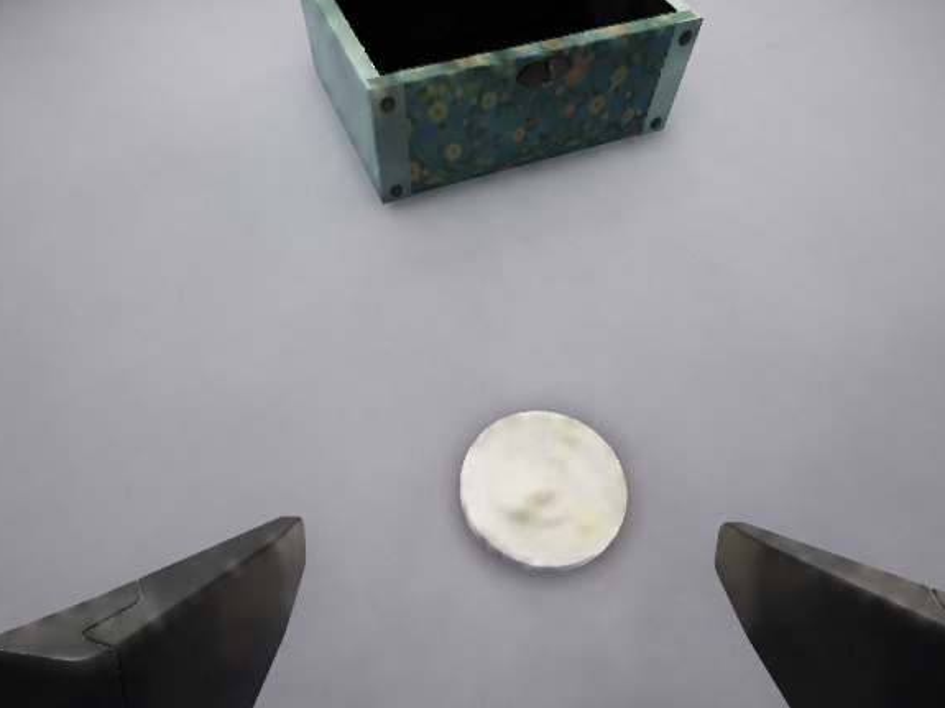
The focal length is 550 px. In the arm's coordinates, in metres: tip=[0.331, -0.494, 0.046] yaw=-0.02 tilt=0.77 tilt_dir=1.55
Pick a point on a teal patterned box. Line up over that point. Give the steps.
Teal patterned box: pixel (423, 27)
Spot straight below the gripper: (488, 610)
Gap right in the picture ~ -0.033 m
Gap up in the picture ~ 0.313 m
Picture right, in the arm's axes = (cos(yaw), sin(yaw)) = (cos(-0.02), sin(-0.02)) = (1.000, -0.020)
Picture up, in the arm's axes = (-sin(yaw), cos(yaw)) = (0.020, 1.000)
Move = gap right * picture right + gap up * picture up = -0.033 * (1.000, -0.020) + 0.313 * (0.020, 1.000) = (-0.027, 0.314) m
Goal = tip + move = (0.331, -0.494) + (-0.027, 0.314) = (0.304, -0.180) m
Distance to move = sqrt((-0.027)**2 + 0.314**2) = 0.315 m
Already lined up (within 0.02 m)? 0.315 >= 0.02, so no
